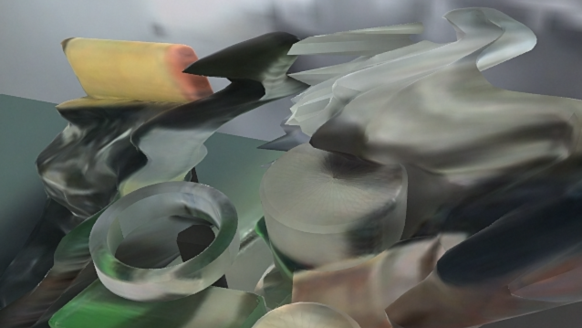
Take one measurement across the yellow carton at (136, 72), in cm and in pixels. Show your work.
Actual size ≈ 4.5 cm
Opposite edges: (135, 99), (138, 41)
Apparent size = √((138 − 135)² + (99 − 41)²) = 58 px
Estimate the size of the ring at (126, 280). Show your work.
Actual size ≈ 8.1 cm
Opposite edges: (93, 259), (237, 223)
Apparent size = √((237 − 93)² + (259 − 223)²) = 148 px
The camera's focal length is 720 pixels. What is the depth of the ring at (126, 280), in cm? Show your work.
Depth = focal length × actual size / apparent size = 720 × 8.1 / 148 = 39.4 cm
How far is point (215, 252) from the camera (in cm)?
39.3
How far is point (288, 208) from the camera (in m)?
0.382
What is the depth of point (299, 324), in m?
0.216
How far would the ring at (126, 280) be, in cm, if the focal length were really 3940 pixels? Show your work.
Depth = focal length × actual size / apparent size = 3940 × 8.1 / 148 = 215.6 cm
